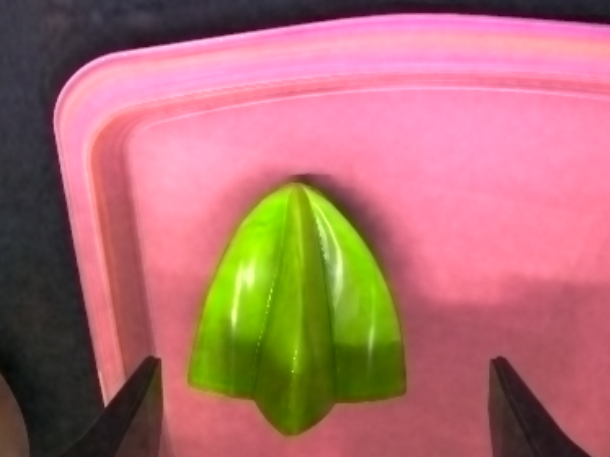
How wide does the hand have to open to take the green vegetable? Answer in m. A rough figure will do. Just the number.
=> 0.05
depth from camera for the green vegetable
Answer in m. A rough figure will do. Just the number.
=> 0.19
